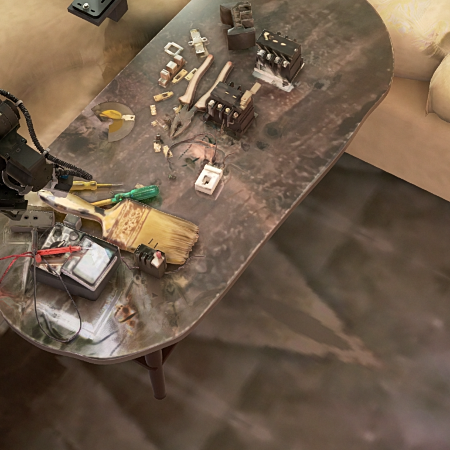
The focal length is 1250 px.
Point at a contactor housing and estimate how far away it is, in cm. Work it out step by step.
Pixel: (244, 37)
Endpoints: (234, 2), (241, 49)
Size in the image = √((241 - 234)² + (49 - 2)²) = 48 px
True size ≈ 9.9 cm
Depth = focal length · true size / size in the image = 1250 · 9.9 / 48 = 257.8 cm
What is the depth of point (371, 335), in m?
2.826
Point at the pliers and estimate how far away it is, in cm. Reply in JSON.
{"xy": [184, 115], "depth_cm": 250.0}
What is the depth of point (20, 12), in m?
2.805
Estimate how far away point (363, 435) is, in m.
2.702
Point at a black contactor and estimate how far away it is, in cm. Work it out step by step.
Pixel: (276, 54)
Endpoints: (267, 82), (287, 35)
Size in the image = √((287 - 267)² + (82 - 35)²) = 51 px
True size ≈ 10.2 cm
Depth = focal length · true size / size in the image = 1250 · 10.2 / 51 = 250.0 cm
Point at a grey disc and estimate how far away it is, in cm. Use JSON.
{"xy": [118, 125], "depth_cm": 250.4}
